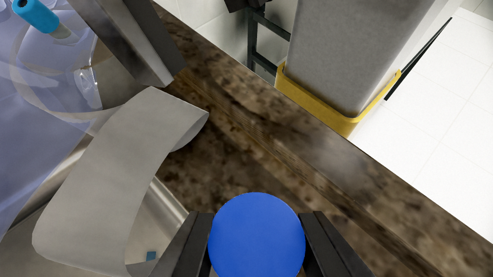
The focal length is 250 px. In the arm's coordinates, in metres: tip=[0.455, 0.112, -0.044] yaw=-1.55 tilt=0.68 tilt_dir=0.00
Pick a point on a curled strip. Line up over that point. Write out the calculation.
Curled strip: pixel (108, 184)
Going straight down, the gripper lands at: (252, 242)
Error right in the image ≈ -0.091 m
Error up in the image ≈ 0.029 m
Image right, in the arm's axes = (cos(yaw), sin(yaw)) = (cos(-1.55), sin(-1.55)) = (0.021, -1.000)
Image up, in the arm's axes = (-sin(yaw), cos(yaw)) = (1.000, 0.021)
Move = error right × image right + error up × image up = -0.091 × (0.021, -1.000) + 0.029 × (1.000, 0.021) = (0.027, 0.092) m
New position = tip + move = (0.455, 0.112) + (0.027, 0.092) = (0.482, 0.204) m
Length of the move = √(0.027² + 0.092²) = 0.096 m
Lined up before moving (within 0.02 m)? 0.096 ≥ 0.02, so no
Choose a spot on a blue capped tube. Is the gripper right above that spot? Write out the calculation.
Blue capped tube: pixel (58, 34)
Going straight down, the gripper lands at: (252, 242)
Error right in the image ≈ -0.141 m
Error up in the image ≈ 0.132 m
Image right, in the arm's axes = (cos(yaw), sin(yaw)) = (cos(-1.55), sin(-1.55)) = (0.021, -1.000)
Image up, in the arm's axes = (-sin(yaw), cos(yaw)) = (1.000, 0.021)
Move = error right × image right + error up × image up = -0.141 × (0.021, -1.000) + 0.132 × (1.000, 0.021) = (0.129, 0.144) m
New position = tip + move = (0.455, 0.112) + (0.129, 0.144) = (0.584, 0.256) m
Length of the move = √(0.129² + 0.144²) = 0.193 m
Lined up (within 0.02 m)? 0.193 ≥ 0.02, so no
